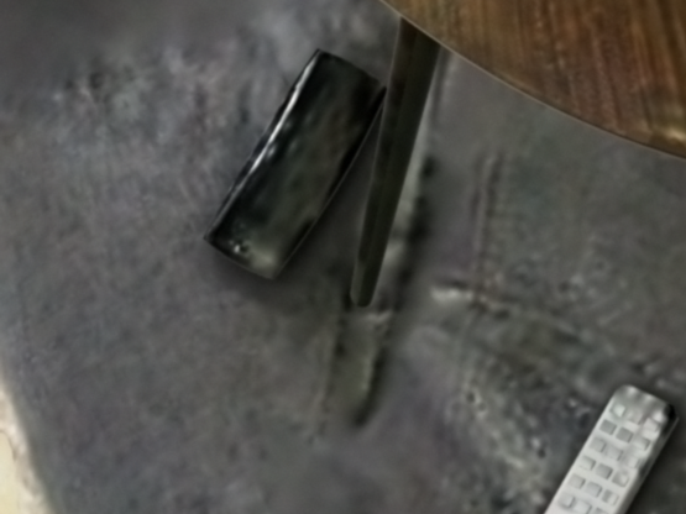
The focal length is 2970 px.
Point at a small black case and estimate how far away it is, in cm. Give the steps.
Position in the image: (309, 177)
Opposite edges: (238, 264), (357, 66)
Span in the image = √((357 - 238)² + (264 - 66)²) = 231 px
True span ≈ 15.9 cm
Distance from the camera = focal length × true span / span in the image = 2970 × 15.9 / 231 = 204.4 cm
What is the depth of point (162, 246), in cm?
206.8
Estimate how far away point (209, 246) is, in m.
2.072
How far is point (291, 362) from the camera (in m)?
2.034
